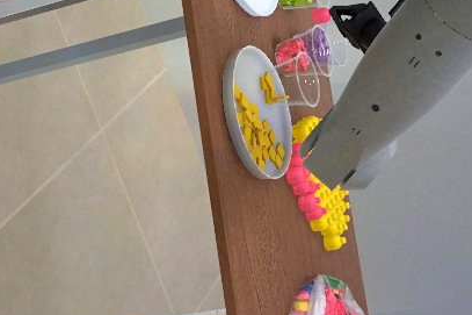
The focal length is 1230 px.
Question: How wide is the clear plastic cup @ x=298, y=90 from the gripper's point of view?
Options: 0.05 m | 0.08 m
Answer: 0.08 m

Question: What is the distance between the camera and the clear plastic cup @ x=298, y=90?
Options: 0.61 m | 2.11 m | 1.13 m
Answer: 2.11 m

